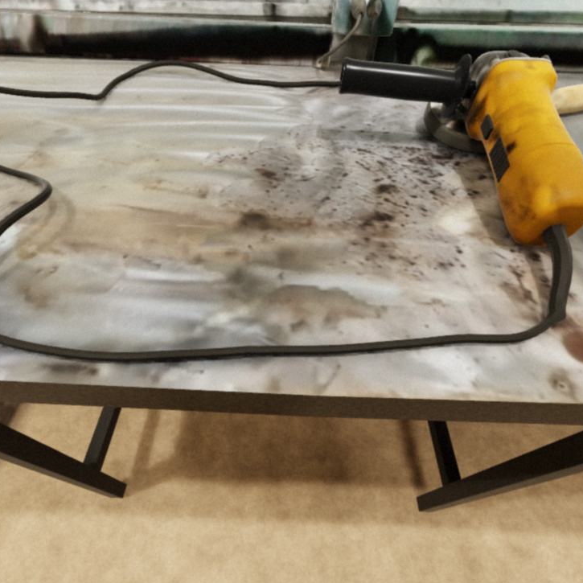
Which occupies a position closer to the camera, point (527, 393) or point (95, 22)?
point (527, 393)

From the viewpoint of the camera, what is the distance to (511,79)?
0.393m

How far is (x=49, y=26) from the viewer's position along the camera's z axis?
2.127 feet

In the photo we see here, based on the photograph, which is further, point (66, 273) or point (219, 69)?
point (219, 69)

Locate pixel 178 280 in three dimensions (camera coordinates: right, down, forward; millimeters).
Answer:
(-102, 0, 279)

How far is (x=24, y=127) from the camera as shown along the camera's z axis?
47.3 cm

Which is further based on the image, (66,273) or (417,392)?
(66,273)

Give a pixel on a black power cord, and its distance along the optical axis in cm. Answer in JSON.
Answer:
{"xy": [563, 257], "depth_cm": 28.7}

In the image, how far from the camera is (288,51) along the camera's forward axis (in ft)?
2.204

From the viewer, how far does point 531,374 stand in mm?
229

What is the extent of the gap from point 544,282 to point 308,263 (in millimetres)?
213

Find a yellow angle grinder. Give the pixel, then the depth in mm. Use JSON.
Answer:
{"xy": [535, 141], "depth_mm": 338}

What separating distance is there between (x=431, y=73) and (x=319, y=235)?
24.6cm

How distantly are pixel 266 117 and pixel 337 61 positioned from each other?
0.283 m

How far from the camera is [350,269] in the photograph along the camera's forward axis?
30.0 centimetres

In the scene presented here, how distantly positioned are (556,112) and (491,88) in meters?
0.072

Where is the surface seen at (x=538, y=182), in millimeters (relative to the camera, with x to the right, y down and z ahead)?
(213, -82, 312)

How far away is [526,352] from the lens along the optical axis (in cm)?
24.3

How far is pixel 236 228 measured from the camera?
13.19 inches
